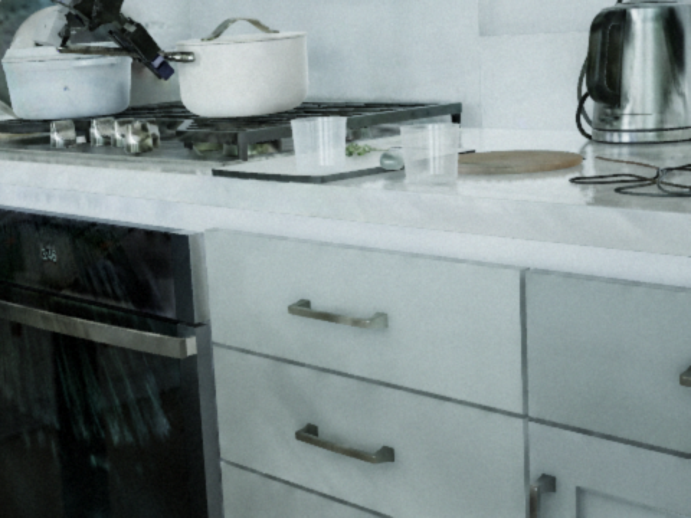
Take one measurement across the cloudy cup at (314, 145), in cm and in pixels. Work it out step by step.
Actual size: about 6.3 cm
Edges: (293, 145), (345, 145)
Apparent size = 345 - 293 = 52 px
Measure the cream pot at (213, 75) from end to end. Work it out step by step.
Actual size: about 19.4 cm
Edges: (180, 83), (307, 73)
Apparent size = sqrt((307 - 180)^2 + (83 - 73)^2) = 127 px
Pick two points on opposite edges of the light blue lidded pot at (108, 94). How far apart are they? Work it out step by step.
Actual size: about 22.2 cm
Edges: (10, 92), (130, 84)
Apparent size = sqrt((130 - 10)^2 + (92 - 84)^2) = 120 px
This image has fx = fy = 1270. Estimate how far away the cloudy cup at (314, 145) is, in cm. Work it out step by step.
Depth = focal length * actual size / apparent size = 1270 * 6.3 / 52 = 153.9 cm
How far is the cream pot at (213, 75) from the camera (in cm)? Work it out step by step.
Depth = focal length * actual size / apparent size = 1270 * 19.4 / 127 = 194.0 cm
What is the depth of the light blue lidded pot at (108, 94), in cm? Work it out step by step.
Depth = focal length * actual size / apparent size = 1270 * 22.2 / 120 = 234.9 cm
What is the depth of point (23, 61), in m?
2.287
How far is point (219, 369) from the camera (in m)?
1.767
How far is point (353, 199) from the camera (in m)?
1.489
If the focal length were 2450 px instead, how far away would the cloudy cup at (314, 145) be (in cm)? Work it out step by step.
Depth = focal length * actual size / apparent size = 2450 * 6.3 / 52 = 296.8 cm
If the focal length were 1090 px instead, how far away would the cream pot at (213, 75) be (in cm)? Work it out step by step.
Depth = focal length * actual size / apparent size = 1090 * 19.4 / 127 = 166.5 cm
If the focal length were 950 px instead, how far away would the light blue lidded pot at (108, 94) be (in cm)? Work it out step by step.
Depth = focal length * actual size / apparent size = 950 * 22.2 / 120 = 175.8 cm
